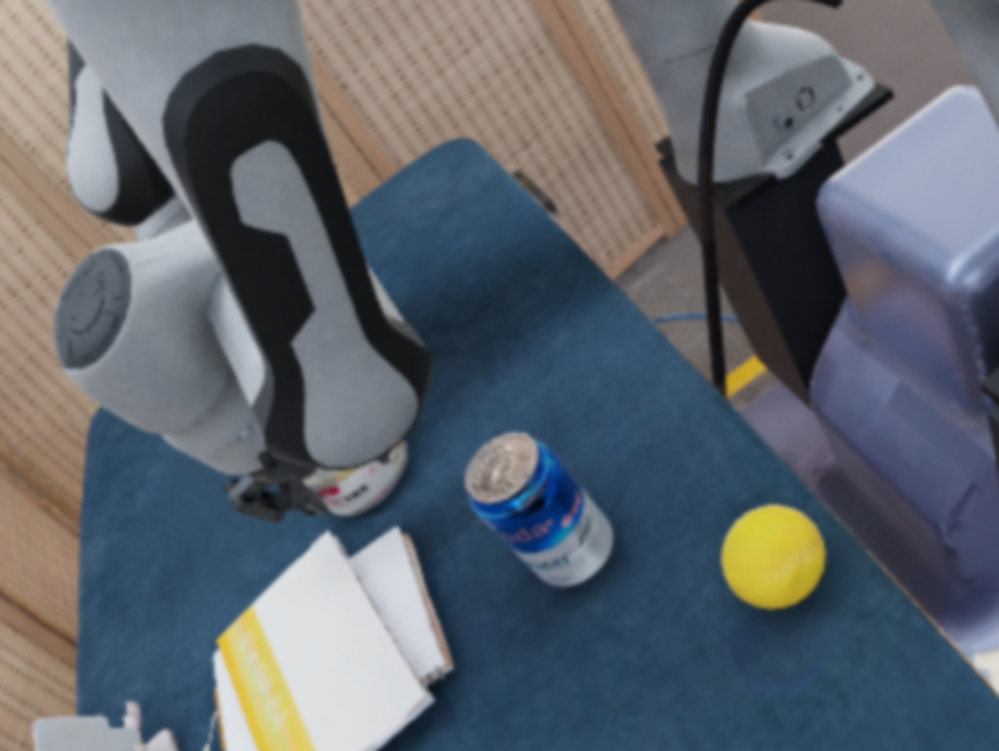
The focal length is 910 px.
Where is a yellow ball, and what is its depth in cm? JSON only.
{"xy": [792, 565], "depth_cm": 50.7}
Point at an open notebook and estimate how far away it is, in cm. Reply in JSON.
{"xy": [413, 632], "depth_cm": 65.6}
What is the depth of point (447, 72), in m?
1.681
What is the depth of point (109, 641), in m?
0.854
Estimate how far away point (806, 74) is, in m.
0.829
